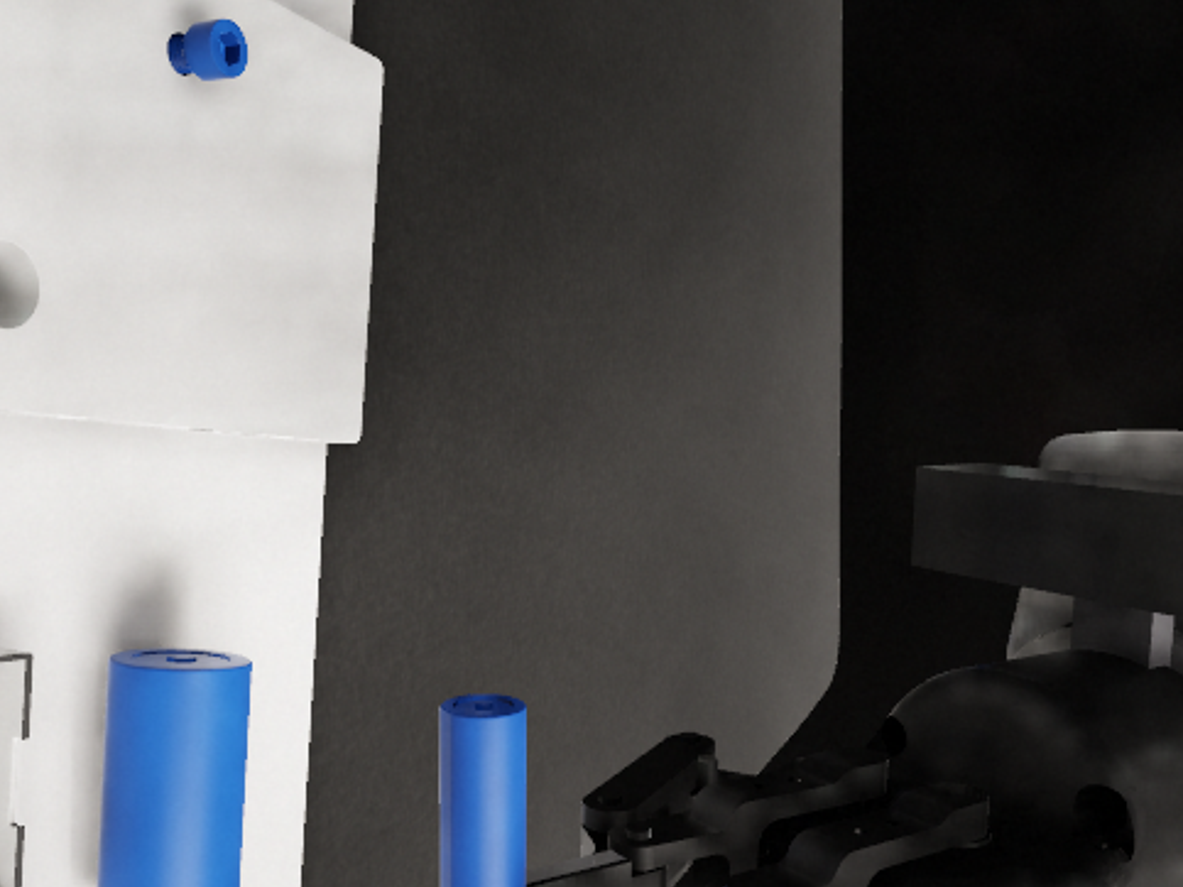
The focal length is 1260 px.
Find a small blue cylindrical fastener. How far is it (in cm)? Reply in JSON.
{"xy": [204, 55], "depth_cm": 27.3}
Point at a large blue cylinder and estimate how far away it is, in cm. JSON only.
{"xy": [162, 873], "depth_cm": 28.0}
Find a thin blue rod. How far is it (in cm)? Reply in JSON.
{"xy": [500, 782], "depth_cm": 20.1}
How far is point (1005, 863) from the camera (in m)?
0.236
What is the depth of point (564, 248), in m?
0.492
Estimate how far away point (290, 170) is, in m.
0.318
